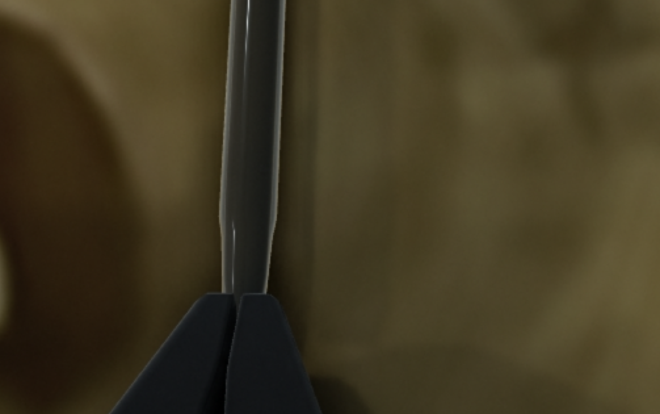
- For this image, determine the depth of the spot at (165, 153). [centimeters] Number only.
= 12.3
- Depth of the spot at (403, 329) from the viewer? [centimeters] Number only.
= 11.8
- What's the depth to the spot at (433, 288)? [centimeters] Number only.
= 11.9
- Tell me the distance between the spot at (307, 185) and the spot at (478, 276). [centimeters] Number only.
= 2.0
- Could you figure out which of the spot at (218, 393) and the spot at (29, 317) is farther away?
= spot at (29, 317)
